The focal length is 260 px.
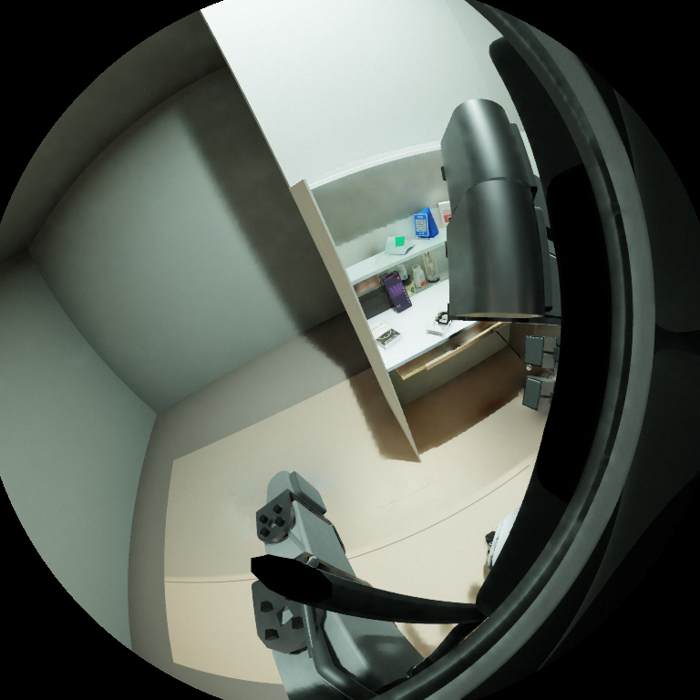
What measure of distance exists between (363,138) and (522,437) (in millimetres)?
1639

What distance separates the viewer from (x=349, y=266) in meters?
1.03

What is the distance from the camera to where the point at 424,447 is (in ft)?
4.52

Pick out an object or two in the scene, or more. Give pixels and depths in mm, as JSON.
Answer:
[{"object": "dark purple smartphone", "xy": [396, 292], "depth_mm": 981}, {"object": "blue sign stand", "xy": [422, 220], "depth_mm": 930}]

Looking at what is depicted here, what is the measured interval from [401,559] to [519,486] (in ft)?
2.30

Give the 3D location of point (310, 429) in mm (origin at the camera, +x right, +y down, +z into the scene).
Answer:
(-288, 579, 1785)

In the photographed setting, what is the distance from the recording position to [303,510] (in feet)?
0.30

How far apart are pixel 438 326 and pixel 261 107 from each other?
102.6 centimetres

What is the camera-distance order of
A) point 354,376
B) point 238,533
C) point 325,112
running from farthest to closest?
point 354,376
point 238,533
point 325,112

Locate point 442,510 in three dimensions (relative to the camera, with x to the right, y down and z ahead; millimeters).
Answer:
(471, 819, 1069)

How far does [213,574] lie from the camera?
1.07 meters

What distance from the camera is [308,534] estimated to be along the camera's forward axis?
0.248 feet

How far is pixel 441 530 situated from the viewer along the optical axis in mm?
996

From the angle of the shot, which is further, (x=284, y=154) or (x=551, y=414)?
(x=284, y=154)

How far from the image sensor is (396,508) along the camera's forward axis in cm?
117.3

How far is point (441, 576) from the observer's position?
814 mm

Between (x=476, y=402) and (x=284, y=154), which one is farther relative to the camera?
(x=476, y=402)

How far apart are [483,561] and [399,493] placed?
1.969ft
